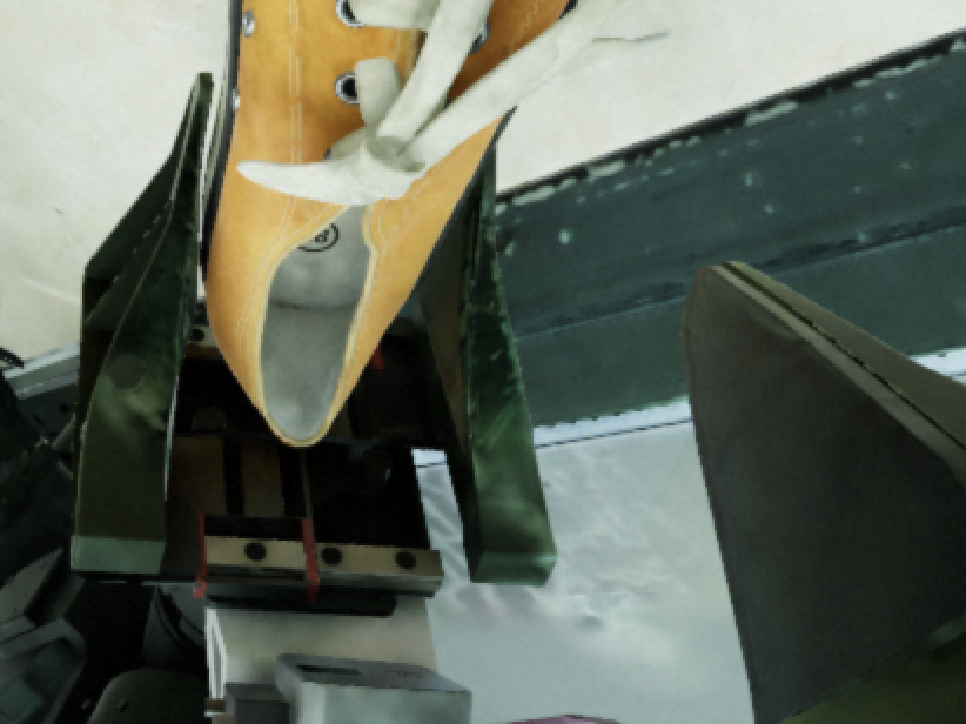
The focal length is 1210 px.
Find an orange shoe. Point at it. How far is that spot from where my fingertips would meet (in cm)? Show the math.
Where the fingertips would meet: pixel (337, 239), depth ≈ 14.2 cm
Orange shoe: pixel (360, 50), depth ≈ 24.4 cm
Ahead = object depth − fingertip depth = 24.4 − 14.2 = 10.2 cm
Right of the fingertips ≈ 0.7 cm
Down from the fingertips ≈ -4.3 cm
Distance = √(ahead² + right² + down²) = √(10.2² + 0.7² + (-4.3)²) = 11.1 cm
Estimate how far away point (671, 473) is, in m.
0.547
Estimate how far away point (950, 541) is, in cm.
8.8
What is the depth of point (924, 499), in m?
0.092
